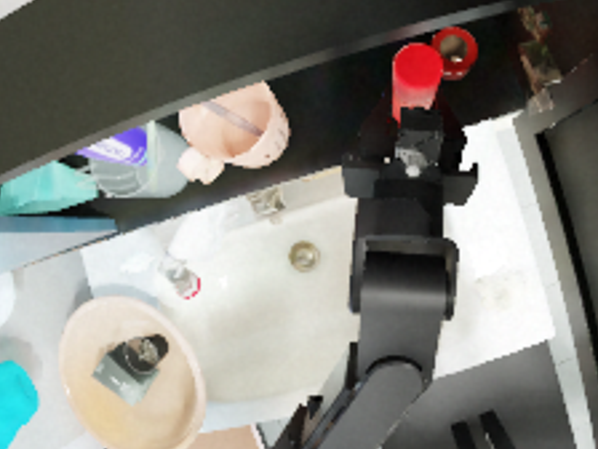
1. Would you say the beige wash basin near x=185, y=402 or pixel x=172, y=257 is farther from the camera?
the beige wash basin near x=185, y=402
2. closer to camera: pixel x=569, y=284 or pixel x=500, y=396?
pixel x=569, y=284
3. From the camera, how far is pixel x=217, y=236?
642 mm
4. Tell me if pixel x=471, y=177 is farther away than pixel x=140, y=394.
no
